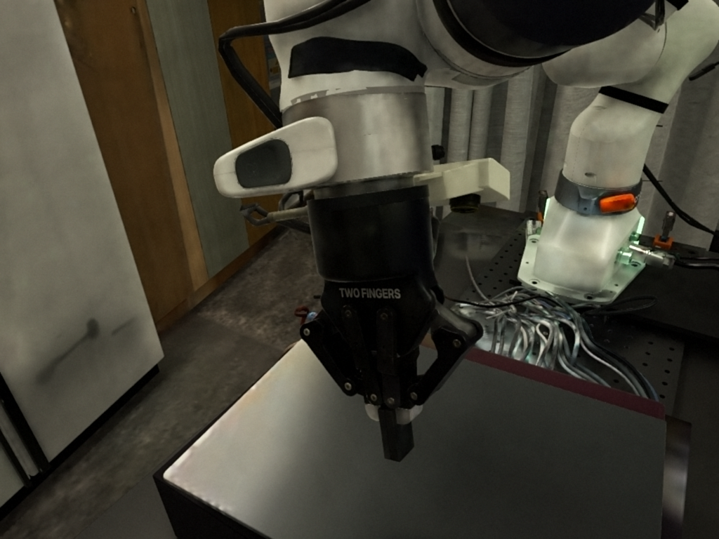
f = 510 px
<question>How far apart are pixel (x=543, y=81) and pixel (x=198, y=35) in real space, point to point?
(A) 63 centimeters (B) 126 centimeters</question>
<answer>(B)</answer>
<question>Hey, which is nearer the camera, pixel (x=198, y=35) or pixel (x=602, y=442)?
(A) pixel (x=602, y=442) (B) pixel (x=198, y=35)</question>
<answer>(A)</answer>
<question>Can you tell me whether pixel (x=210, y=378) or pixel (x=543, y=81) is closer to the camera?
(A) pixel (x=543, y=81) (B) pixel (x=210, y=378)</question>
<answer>(A)</answer>
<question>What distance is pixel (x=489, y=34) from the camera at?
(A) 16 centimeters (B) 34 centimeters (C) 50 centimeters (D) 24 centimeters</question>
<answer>(D)</answer>
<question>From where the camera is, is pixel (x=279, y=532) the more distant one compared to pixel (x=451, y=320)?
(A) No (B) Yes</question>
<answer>(B)</answer>
